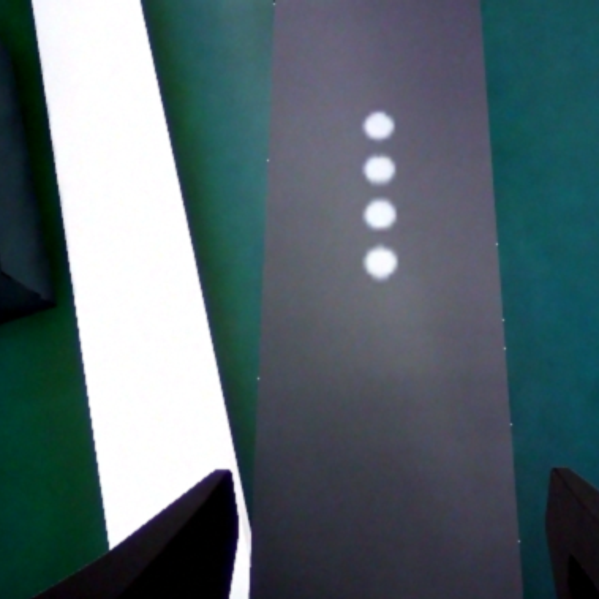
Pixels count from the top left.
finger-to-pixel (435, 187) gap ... 2.2in
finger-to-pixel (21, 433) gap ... 5.6in
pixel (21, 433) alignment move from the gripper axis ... 4.5in left, then 1.7in down
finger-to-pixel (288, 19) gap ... 3.3in
